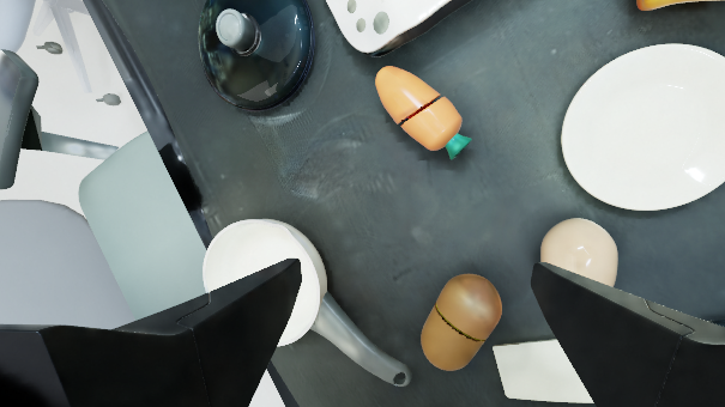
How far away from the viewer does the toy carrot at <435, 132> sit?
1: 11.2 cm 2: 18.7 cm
2: 18.7 cm
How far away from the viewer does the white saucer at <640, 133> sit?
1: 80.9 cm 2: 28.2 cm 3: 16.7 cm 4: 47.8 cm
3: 16.7 cm
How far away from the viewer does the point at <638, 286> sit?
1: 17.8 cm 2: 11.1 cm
1: 17.8 cm
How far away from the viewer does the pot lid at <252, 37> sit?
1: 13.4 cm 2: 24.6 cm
2: 24.6 cm
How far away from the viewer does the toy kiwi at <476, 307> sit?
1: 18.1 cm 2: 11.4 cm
1: 18.1 cm
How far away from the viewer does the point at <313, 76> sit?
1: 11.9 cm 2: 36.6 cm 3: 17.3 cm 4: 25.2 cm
4: 25.2 cm
